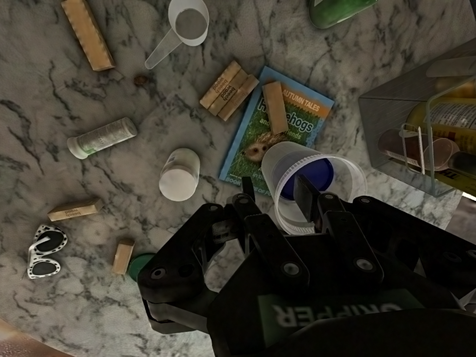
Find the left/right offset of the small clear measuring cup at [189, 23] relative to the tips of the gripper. left 0.085 m
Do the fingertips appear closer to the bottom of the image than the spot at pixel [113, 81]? yes
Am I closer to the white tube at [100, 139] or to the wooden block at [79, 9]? the white tube
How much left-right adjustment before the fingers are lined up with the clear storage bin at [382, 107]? right 0.195 m
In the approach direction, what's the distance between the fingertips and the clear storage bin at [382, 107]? 0.168 m
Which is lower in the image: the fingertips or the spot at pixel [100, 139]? the fingertips
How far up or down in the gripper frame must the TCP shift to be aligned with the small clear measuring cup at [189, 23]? up 0.153 m
